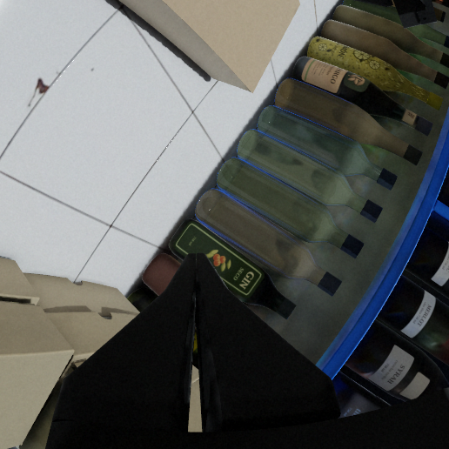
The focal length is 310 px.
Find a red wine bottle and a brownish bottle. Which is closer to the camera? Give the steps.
Red wine bottle: at (438, 319), depth ~ 33.1 cm
Brownish bottle: at (276, 257), depth ~ 49.0 cm
Depths: 33.1 < 49.0
Closer to the camera: red wine bottle
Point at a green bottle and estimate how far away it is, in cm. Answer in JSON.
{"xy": [291, 217], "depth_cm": 49.7}
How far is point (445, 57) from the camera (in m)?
0.482
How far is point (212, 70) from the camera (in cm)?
37.2
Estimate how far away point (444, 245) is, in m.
0.358
